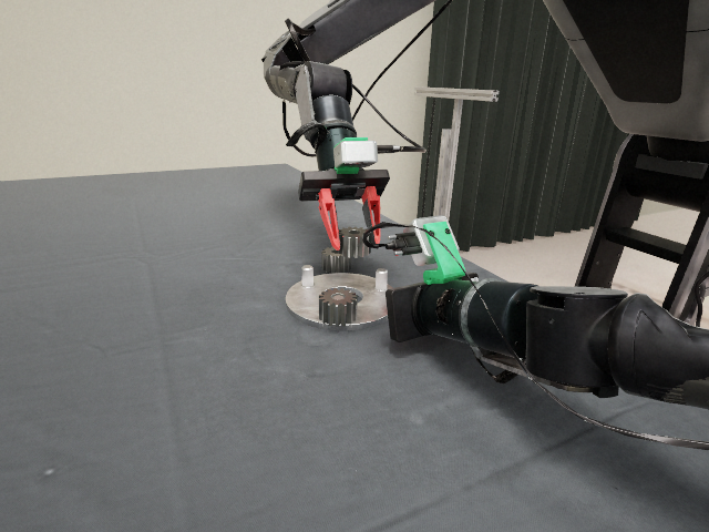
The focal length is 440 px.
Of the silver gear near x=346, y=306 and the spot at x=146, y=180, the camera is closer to the silver gear near x=346, y=306.
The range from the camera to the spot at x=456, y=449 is 32.8cm.
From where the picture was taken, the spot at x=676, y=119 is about 58.4cm away.
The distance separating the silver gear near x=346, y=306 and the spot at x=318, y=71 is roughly 32.0cm.
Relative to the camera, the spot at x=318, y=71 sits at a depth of 57.5cm.
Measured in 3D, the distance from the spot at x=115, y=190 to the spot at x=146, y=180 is 11.6cm.
